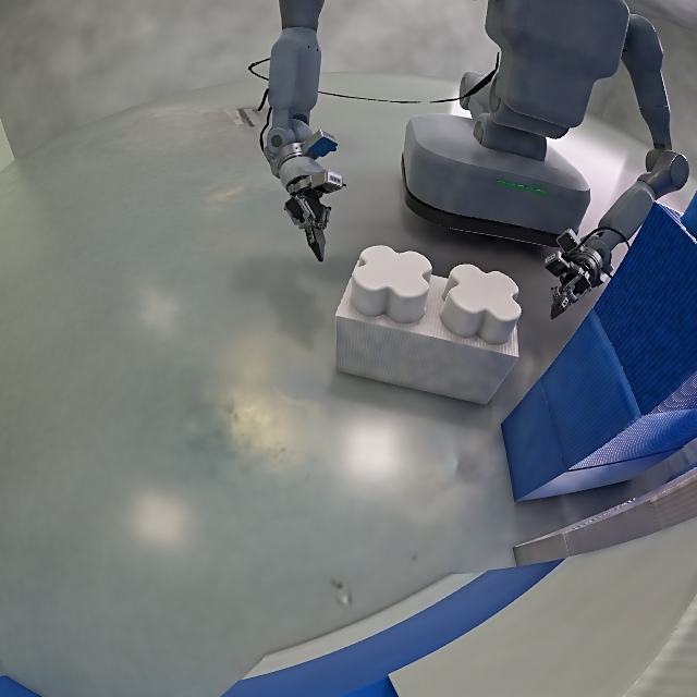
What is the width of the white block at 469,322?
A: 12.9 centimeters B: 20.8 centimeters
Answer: B
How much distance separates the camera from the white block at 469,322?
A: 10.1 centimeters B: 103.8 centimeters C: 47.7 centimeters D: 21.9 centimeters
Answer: C
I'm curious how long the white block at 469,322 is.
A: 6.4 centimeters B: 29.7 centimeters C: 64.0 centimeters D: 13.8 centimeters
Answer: B
